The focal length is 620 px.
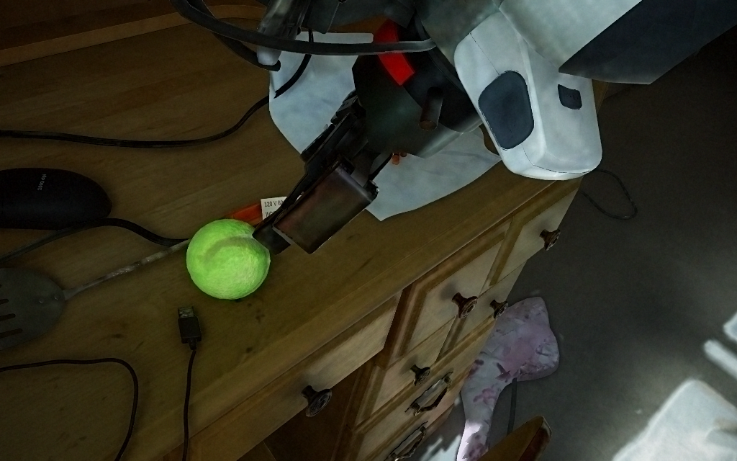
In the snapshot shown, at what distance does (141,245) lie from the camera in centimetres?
51.7

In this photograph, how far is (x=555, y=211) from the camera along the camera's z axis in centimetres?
78.7

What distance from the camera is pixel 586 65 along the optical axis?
19.0 cm

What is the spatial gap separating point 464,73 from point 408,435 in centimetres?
88.2

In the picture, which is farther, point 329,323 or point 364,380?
point 364,380

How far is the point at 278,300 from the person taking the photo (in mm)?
503

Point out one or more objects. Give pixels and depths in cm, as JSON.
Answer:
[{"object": "black power cord", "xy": [61, 135], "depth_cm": 58.3}, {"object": "yellow tennis ball", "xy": [215, 245], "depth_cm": 45.2}, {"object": "orange handled spatula", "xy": [21, 292], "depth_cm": 44.3}]

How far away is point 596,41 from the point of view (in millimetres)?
176

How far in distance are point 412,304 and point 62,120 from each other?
393mm

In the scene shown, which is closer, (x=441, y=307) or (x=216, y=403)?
(x=216, y=403)

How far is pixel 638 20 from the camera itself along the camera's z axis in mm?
167

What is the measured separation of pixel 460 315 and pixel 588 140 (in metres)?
0.408

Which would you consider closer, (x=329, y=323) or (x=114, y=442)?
(x=114, y=442)

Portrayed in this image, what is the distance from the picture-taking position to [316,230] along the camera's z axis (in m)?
0.335

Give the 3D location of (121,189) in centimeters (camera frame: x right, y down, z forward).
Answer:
(-22.2, -3.7, 56.0)

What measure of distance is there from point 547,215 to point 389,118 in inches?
19.50

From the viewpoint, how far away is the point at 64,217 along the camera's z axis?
0.502 meters

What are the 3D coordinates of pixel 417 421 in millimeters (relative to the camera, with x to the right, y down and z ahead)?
(83, 320, 1041)
